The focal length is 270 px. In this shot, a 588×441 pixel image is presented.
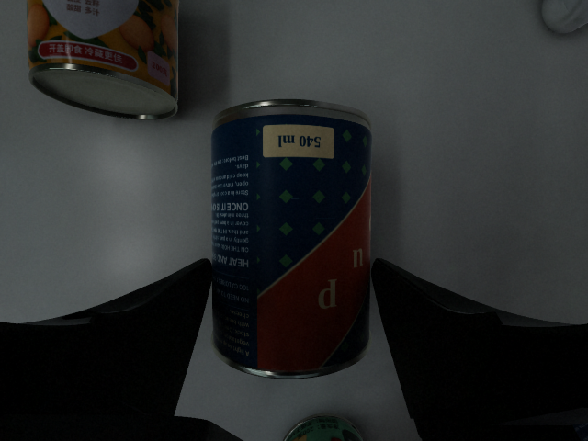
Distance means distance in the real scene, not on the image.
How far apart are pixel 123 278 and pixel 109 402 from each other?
0.13 meters

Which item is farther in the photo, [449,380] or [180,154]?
[180,154]

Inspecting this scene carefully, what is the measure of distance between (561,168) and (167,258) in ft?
0.99

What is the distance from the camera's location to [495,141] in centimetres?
20.1

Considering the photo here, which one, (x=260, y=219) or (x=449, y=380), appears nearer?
(x=449, y=380)

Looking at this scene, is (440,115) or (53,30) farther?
(440,115)

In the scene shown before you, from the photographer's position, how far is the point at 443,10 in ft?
0.64

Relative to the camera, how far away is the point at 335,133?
108 mm

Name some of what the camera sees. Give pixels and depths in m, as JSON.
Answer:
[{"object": "blue can", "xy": [303, 299], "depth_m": 0.107}]

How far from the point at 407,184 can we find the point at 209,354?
0.19m

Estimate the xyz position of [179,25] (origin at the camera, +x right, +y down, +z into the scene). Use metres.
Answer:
(-0.077, -0.132, 0.180)

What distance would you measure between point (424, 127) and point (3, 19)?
289mm

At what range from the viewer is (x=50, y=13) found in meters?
0.11

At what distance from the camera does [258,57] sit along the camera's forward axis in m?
0.18

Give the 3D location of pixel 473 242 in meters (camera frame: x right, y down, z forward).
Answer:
(0.136, 0.016, 0.203)

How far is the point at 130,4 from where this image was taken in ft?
0.40

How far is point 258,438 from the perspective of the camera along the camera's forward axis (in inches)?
7.65

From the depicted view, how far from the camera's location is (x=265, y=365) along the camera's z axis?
0.11 m
